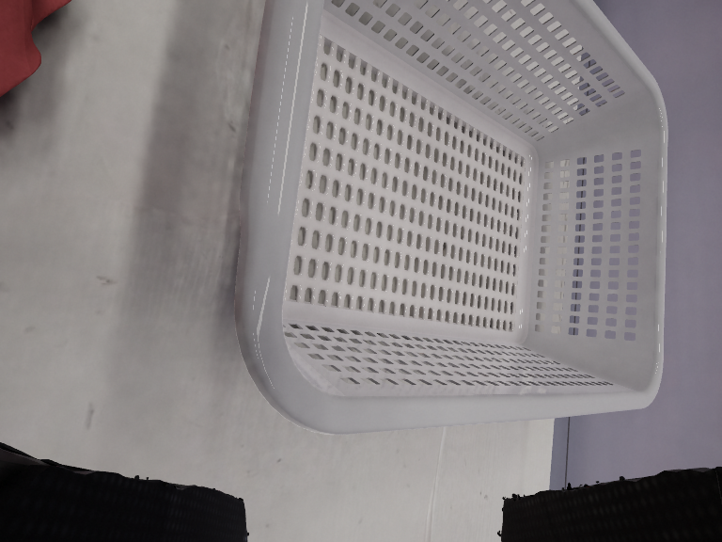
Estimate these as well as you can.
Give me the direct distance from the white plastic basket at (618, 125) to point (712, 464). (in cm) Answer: 30.7
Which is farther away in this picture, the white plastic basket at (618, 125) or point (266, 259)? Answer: white plastic basket at (618, 125)
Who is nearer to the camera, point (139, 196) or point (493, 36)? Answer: point (139, 196)
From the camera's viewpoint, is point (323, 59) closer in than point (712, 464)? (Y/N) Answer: Y
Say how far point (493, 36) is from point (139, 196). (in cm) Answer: 24.8
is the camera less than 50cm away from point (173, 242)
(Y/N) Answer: Y
